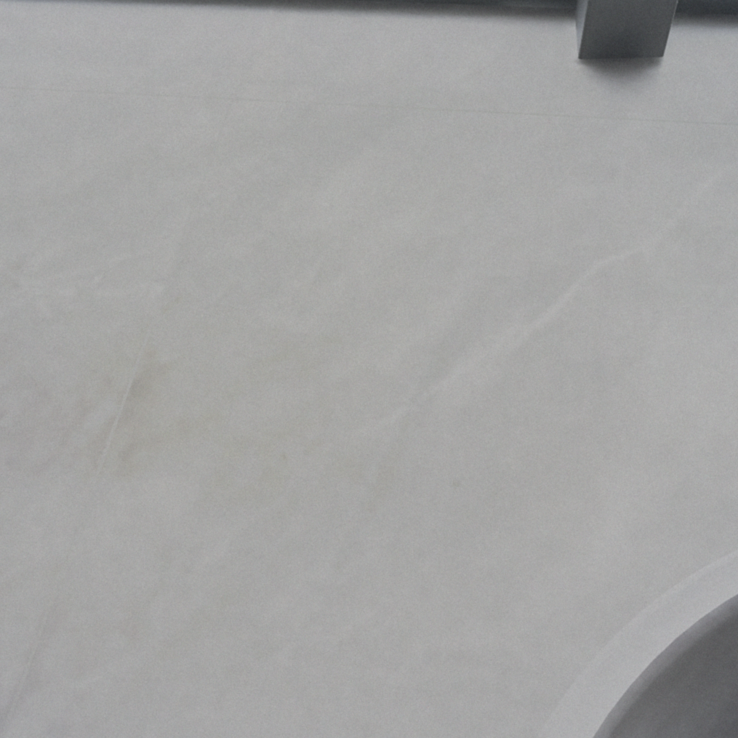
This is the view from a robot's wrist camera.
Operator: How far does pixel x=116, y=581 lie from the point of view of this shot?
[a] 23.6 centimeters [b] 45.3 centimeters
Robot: b
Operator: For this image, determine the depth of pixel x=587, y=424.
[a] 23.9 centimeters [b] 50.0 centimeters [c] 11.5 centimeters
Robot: b
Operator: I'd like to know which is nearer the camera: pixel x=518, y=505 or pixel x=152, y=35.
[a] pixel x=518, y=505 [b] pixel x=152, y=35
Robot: a
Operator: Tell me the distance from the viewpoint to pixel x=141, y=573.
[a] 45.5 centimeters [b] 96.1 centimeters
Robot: a
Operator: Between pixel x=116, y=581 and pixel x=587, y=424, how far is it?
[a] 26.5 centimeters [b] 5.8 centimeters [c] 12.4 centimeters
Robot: a
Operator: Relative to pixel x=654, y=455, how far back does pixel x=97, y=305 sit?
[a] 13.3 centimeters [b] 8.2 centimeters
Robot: b
